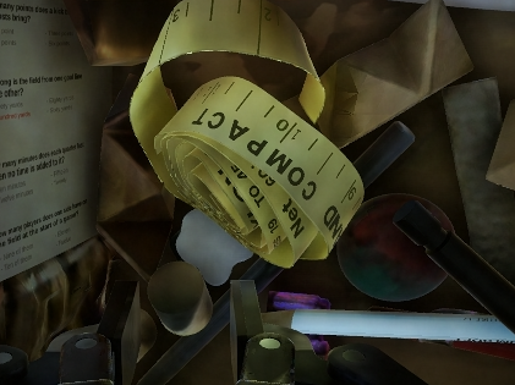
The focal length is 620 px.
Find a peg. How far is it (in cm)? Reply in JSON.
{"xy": [179, 311], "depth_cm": 19.1}
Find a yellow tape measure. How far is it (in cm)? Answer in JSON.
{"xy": [290, 177], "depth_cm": 15.3}
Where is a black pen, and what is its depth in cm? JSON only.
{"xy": [416, 225], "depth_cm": 16.1}
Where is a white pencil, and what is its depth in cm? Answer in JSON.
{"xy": [458, 325], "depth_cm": 17.9}
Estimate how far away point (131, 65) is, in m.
0.208
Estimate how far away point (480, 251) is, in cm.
18.1
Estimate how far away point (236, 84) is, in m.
0.160
